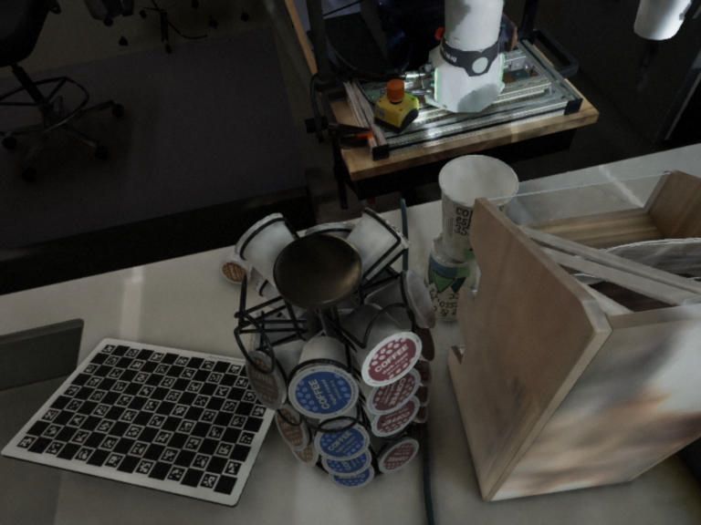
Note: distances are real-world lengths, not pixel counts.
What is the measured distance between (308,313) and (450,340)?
278 millimetres

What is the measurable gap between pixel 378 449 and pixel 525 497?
187mm

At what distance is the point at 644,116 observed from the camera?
6.688ft

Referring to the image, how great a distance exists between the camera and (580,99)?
43.06 inches

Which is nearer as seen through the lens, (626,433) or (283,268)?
(283,268)

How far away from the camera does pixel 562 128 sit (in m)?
1.124

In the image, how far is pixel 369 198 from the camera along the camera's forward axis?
1.183m

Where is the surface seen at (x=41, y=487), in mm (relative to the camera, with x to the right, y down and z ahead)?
(-500, 364, 768)

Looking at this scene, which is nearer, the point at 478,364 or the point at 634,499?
the point at 478,364

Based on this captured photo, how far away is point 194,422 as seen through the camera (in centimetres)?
59.1

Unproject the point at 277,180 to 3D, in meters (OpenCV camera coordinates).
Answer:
(-0.334, -0.376, 2.189)

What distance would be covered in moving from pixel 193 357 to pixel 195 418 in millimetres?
109

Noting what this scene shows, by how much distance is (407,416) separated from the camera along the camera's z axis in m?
0.433

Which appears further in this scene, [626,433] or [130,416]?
[130,416]

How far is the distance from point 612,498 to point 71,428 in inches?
25.41

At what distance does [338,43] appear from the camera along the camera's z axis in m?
1.324

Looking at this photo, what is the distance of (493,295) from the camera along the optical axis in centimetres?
38.7
